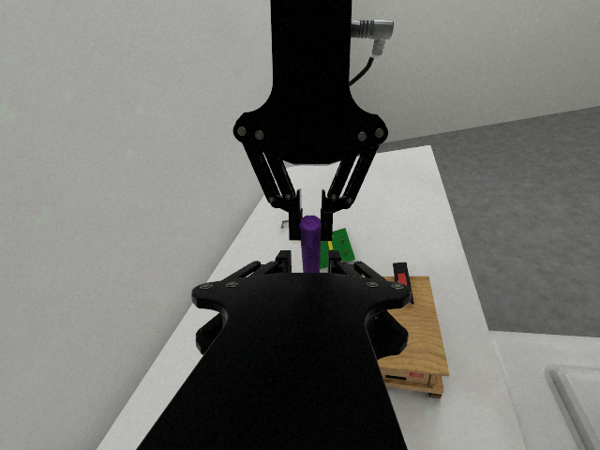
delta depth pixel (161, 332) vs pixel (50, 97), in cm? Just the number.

10.6

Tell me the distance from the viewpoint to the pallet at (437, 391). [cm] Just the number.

20.3

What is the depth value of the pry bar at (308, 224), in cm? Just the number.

14.0

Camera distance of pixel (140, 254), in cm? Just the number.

38.8

